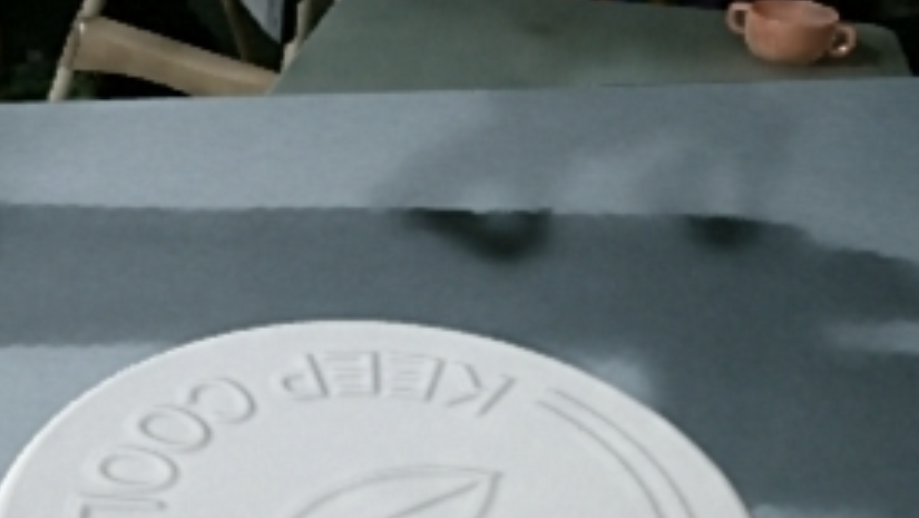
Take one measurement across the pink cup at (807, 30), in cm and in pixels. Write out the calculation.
Real span ≈ 14.7 cm
Edge pixels: (731, 30), (855, 30)
Apparent span = 855 - 731 = 124 px
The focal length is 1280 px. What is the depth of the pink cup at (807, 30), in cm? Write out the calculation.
Distance from the camera = focal length · real span / apparent span = 1280 · 14.7 / 124 = 151.7 cm
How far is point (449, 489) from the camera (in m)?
0.068
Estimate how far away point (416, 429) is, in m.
0.072
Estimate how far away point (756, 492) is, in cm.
41.0
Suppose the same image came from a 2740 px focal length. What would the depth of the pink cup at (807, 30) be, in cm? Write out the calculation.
Distance from the camera = focal length · real span / apparent span = 2740 · 14.7 / 124 = 324.8 cm
